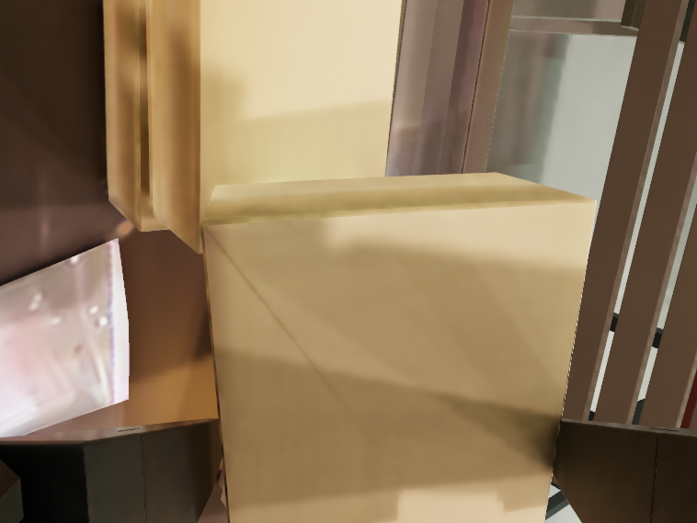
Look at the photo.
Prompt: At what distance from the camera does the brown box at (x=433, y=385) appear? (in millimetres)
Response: That's 150 mm.

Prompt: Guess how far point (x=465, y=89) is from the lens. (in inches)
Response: Roughly 33.3 in from the viewpoint.

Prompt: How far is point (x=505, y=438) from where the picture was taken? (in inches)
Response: I'd estimate 6.3 in.

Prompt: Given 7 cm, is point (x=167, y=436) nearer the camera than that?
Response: no

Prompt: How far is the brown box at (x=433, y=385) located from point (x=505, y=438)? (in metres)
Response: I get 0.027 m.

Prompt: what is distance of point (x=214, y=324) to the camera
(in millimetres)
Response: Estimated at 131 mm.

